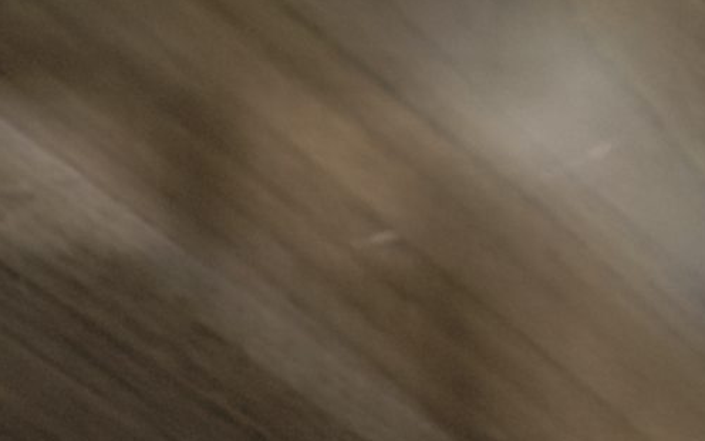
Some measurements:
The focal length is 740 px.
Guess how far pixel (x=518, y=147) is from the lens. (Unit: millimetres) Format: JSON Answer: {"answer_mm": 117}
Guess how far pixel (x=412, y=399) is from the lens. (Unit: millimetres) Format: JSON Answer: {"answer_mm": 127}
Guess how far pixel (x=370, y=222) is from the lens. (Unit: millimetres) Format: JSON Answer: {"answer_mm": 120}
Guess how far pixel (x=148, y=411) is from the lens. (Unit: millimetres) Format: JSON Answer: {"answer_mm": 130}
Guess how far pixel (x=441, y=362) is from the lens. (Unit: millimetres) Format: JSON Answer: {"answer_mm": 125}
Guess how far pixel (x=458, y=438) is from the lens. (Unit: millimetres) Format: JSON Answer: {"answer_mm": 128}
